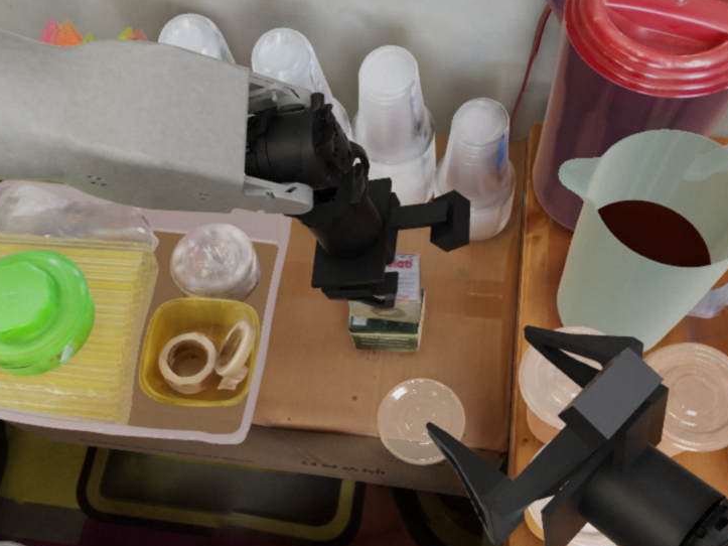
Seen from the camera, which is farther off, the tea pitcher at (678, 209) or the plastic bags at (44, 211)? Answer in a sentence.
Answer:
The plastic bags lie farther out.
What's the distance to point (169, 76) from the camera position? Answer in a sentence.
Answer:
It's roughly 52.9 centimeters from the lens.
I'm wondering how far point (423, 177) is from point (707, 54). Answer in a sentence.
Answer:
It comes to 33.8 centimeters.
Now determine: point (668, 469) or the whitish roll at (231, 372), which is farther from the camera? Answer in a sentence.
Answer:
The more distant is the whitish roll at (231, 372).
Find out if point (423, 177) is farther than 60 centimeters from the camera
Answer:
Yes.
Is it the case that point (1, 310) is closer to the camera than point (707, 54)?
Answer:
No.
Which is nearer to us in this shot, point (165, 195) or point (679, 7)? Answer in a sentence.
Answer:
Point (165, 195) sits closer.
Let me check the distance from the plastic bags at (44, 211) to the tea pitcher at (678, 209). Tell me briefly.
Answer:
Roughly 68.8 centimeters in a straight line.
